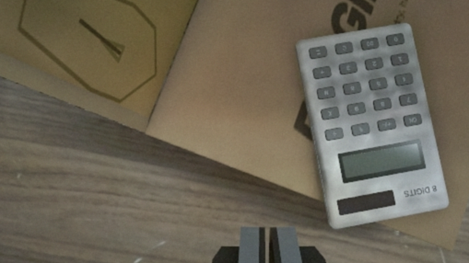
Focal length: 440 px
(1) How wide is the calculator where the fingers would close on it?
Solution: The calculator: about 55 mm.
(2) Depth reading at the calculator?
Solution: Estimated at 198 mm.
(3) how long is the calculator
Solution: I'd say 86 mm.
